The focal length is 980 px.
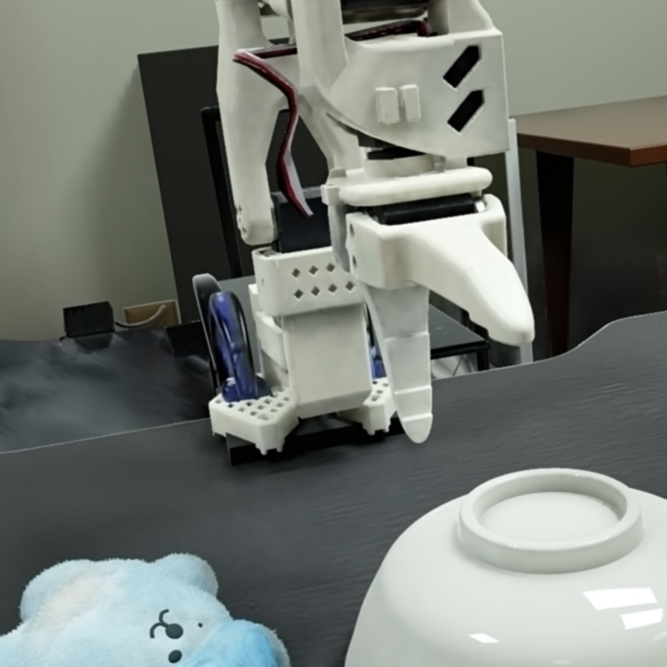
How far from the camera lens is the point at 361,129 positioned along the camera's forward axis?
0.30 m

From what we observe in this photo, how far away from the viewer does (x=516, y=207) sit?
6.860 ft

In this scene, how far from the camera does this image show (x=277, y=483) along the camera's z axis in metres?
0.47

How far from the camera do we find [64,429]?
3.937 feet

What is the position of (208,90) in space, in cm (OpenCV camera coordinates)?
(-26.4, -51.2, 207.2)

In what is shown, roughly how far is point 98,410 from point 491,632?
41.14 inches

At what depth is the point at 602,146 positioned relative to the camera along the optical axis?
1.67 m

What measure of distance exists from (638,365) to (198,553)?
289mm

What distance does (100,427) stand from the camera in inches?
47.13

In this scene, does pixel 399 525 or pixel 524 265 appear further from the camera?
pixel 524 265

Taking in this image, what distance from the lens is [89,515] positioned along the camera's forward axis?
463mm

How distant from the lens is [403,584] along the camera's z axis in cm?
29.1

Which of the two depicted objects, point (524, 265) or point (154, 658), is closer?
point (154, 658)

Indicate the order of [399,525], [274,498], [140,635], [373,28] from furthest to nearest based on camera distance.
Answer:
[274,498]
[399,525]
[373,28]
[140,635]

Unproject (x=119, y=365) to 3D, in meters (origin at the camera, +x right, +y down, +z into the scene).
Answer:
(-0.291, 0.043, 1.350)

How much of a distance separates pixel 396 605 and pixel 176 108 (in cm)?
189.9

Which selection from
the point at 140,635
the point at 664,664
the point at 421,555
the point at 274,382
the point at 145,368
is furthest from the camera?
the point at 145,368

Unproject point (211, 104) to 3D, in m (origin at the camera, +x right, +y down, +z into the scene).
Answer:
(-0.258, -0.485, 2.080)

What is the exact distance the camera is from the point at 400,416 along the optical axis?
35.6 centimetres

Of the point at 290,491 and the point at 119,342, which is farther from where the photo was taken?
the point at 119,342

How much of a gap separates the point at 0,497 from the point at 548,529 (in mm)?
309

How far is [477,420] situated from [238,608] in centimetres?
19.5
